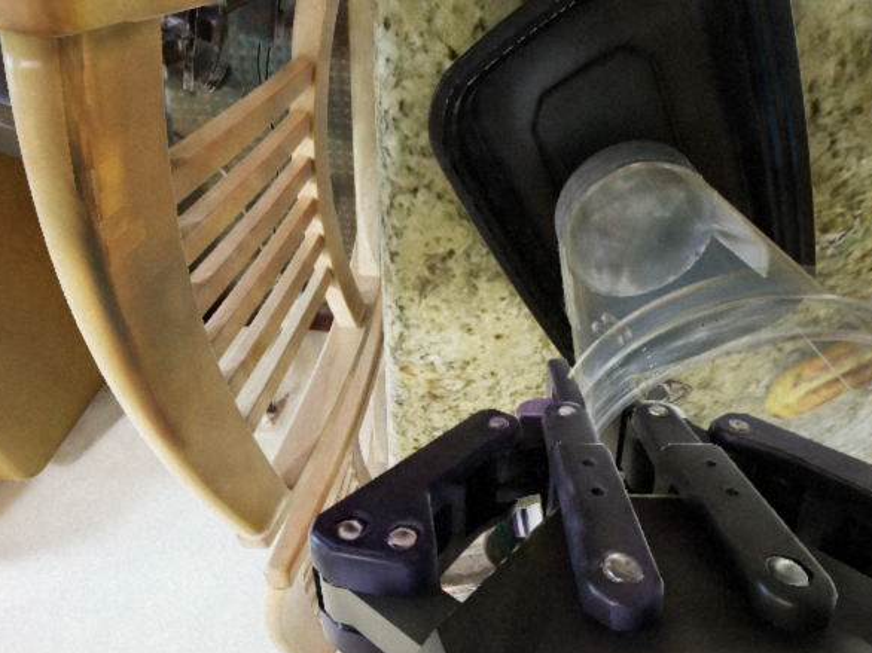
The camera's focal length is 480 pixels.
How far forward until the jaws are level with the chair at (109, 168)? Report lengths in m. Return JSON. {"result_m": 0.068}
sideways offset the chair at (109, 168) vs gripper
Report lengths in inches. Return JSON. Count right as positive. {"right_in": -8.0}
